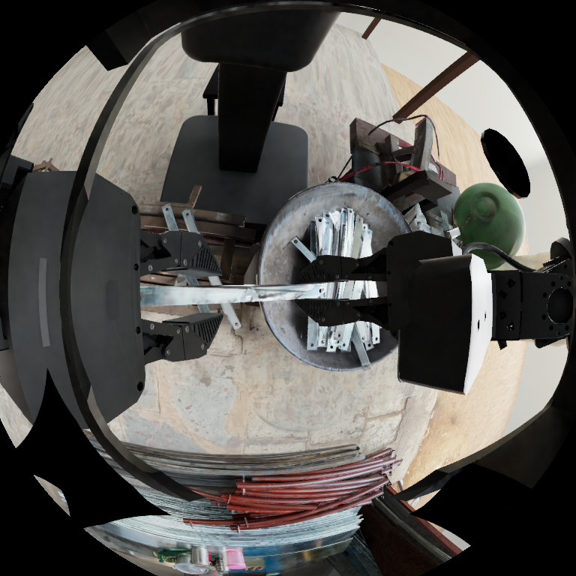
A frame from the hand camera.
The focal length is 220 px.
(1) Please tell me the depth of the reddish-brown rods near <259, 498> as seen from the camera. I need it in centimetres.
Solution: Somewhere near 85.4 cm.
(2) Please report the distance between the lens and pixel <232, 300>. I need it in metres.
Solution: 0.222 m.
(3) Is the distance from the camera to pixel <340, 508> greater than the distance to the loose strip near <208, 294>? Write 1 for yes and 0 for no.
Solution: 1
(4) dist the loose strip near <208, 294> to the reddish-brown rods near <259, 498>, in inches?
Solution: My estimate is 55.1 in.
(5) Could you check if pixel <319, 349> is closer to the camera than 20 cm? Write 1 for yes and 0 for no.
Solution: 0
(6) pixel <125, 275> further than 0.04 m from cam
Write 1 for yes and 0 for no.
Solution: 1
